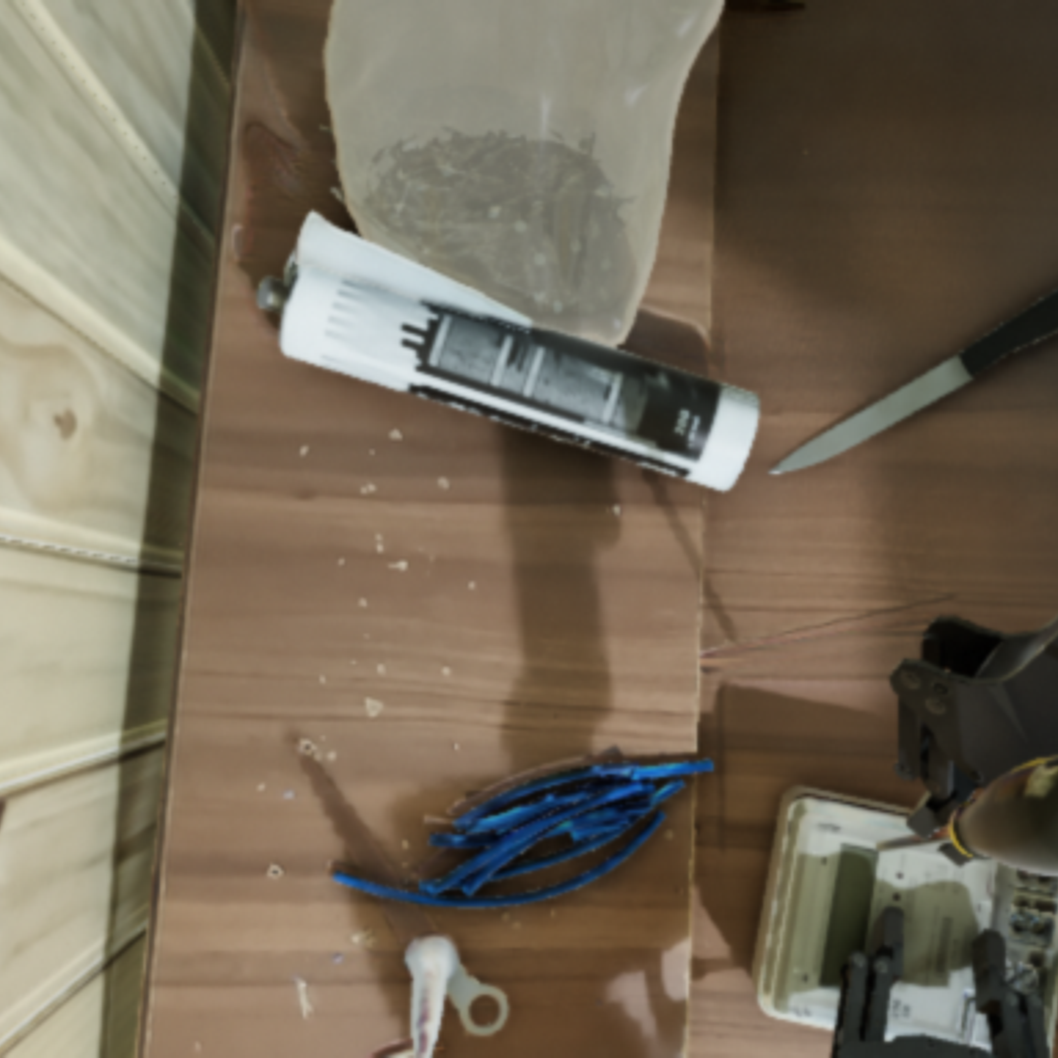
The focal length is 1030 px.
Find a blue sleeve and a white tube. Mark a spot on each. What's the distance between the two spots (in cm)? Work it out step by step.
Blue sleeve: pixel (491, 825), depth ≈ 48.7 cm
White tube: pixel (329, 238), depth ≈ 45.6 cm
Offset across the image ≈ 27.7 cm
Depth offset = 48.7 - 45.6 = 3.1 cm
Distance = √(offset across the image² + depth offset²) = √(27.7² + 3.1²) = 27.9 cm
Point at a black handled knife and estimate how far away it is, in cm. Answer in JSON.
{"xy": [1020, 332], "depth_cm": 53.9}
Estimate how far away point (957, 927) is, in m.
0.47
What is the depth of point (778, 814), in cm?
52.6
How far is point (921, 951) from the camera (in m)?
0.47
